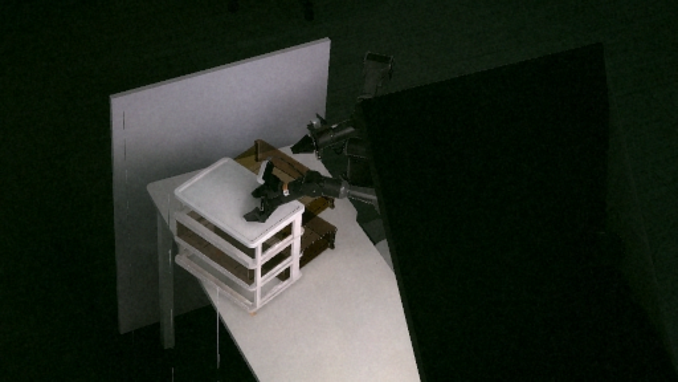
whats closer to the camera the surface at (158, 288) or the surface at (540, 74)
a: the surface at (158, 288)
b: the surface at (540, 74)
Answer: b
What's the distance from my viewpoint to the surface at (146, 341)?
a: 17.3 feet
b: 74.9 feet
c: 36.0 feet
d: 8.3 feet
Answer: a
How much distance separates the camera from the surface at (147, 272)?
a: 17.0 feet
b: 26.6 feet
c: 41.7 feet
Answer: a
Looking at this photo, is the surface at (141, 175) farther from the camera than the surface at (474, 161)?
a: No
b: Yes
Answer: b
